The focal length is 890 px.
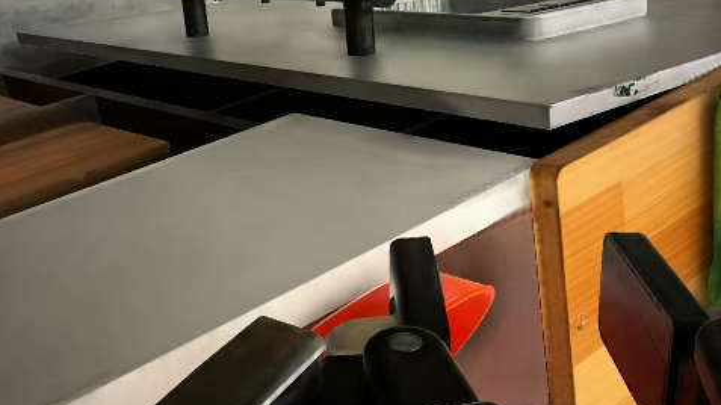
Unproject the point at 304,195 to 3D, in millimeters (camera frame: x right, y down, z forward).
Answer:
(-20, -2, 319)

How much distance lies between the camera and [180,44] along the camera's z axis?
54.3cm

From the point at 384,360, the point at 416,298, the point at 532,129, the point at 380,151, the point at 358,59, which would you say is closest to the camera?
the point at 384,360

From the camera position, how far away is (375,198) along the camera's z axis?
306 mm

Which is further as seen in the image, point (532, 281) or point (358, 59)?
point (358, 59)

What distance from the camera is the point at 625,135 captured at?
1.057 ft

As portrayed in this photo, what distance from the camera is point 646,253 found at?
155 mm

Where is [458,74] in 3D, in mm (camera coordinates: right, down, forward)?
(42, -55, 381)

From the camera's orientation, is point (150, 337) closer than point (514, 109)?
Yes

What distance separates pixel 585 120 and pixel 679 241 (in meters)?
0.26

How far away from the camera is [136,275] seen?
0.903 ft

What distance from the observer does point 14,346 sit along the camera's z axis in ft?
0.80

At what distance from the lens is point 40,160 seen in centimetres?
47.5

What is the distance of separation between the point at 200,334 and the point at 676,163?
20.7 cm

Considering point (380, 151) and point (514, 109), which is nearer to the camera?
point (514, 109)

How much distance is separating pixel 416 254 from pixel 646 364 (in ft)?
0.14

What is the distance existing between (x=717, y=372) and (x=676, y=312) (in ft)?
0.07

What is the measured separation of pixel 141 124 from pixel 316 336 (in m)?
0.44

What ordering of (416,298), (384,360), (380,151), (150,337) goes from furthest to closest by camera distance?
(380,151) > (150,337) > (416,298) > (384,360)

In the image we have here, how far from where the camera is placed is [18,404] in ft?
0.70

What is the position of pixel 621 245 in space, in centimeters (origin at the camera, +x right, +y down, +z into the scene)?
(4.6, 0.8, 15.9)

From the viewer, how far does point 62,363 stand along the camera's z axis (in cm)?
23.0

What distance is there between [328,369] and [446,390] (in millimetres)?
23
